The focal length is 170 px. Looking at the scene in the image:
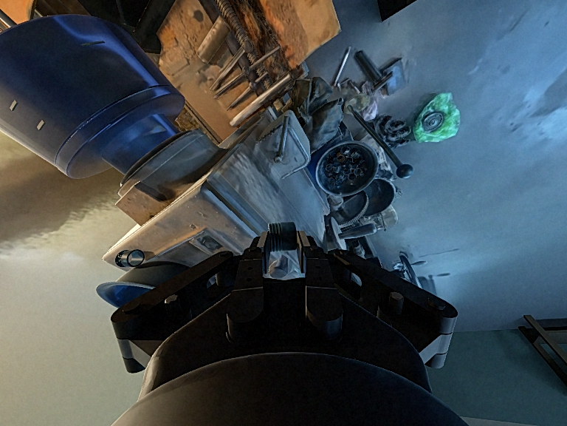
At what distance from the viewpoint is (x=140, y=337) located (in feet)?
0.200

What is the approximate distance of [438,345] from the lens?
6.2 cm

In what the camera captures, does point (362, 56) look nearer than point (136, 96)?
No

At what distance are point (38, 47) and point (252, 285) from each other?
0.306 m

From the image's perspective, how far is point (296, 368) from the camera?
0.022 m

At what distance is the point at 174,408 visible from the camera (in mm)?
20

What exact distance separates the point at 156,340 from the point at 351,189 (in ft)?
2.100

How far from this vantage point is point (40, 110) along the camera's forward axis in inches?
6.78

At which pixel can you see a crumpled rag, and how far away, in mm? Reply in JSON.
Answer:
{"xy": [315, 124], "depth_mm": 458}

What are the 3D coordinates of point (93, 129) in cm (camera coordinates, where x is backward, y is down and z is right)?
(-18.8, -9.4, -21.6)

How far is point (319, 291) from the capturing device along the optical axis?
0.204 ft

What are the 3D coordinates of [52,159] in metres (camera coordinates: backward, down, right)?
(-0.205, -0.066, -0.286)

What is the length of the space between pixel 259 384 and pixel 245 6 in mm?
821

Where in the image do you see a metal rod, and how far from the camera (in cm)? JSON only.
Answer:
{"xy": [245, 48], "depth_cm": 47.5}

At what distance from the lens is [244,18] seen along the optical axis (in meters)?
0.521

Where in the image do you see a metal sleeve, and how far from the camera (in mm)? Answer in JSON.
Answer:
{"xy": [287, 237], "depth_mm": 150}

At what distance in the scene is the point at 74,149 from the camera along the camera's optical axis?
19.2 cm

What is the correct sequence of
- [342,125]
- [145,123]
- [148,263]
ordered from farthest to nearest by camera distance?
[342,125] → [148,263] → [145,123]

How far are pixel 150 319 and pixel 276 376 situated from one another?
7.1 cm

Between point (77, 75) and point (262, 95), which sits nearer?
point (77, 75)
